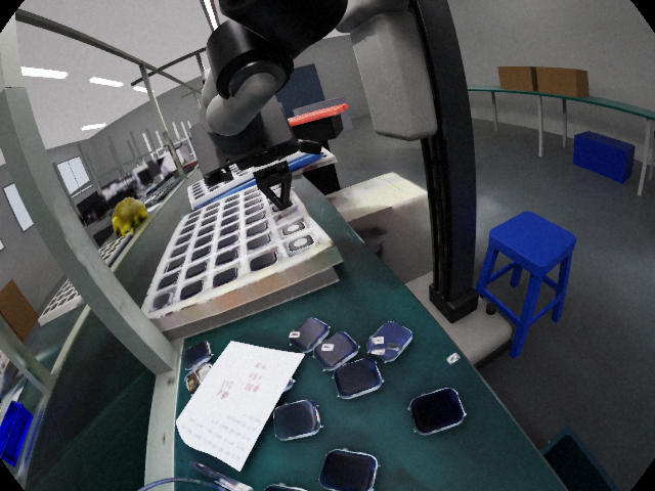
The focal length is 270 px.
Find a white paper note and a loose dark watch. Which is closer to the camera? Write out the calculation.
White paper note: pixel (266, 372), depth ≈ 26.3 cm
Loose dark watch: pixel (302, 335), depth ≈ 30.2 cm
Depths: 26.3 < 30.2
Closer to the camera: white paper note
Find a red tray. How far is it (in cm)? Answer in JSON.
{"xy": [341, 107], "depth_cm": 120.8}
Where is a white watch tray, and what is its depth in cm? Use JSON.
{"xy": [226, 293], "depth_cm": 34.4}
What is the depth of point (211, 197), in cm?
78.5
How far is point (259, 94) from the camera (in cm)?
15.4
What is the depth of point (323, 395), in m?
0.24
